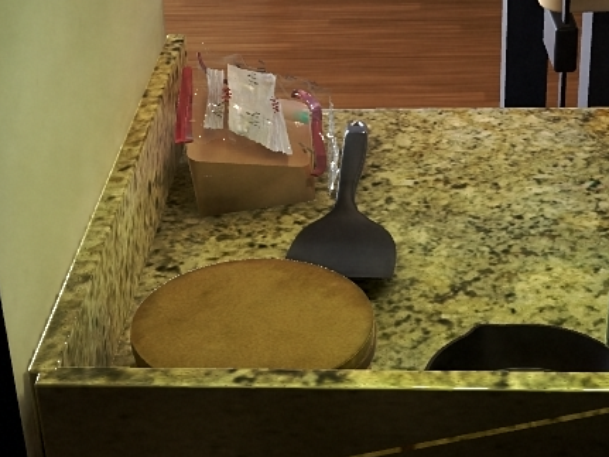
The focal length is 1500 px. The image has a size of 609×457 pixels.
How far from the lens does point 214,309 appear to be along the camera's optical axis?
1.10m

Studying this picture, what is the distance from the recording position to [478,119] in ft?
5.11

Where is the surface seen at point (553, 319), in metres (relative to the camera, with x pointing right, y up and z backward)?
(0.203, -0.074, -1.222)

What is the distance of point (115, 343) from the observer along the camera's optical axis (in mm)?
1195

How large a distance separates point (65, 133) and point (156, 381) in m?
0.23

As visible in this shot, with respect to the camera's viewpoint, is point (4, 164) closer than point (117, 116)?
Yes

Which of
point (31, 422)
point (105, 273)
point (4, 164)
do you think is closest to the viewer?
point (4, 164)

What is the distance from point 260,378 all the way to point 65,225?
22.6 centimetres

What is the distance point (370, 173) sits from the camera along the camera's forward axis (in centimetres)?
146.1

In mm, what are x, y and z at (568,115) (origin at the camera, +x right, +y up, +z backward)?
(274, 117, -1556)

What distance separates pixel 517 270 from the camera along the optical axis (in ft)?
4.23

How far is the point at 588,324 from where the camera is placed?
1.21 meters

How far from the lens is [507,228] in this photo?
1.35 m

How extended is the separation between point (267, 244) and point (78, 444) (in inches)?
14.90

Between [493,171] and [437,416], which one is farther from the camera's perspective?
[493,171]

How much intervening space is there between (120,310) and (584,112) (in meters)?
0.59

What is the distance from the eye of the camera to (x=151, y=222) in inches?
53.22
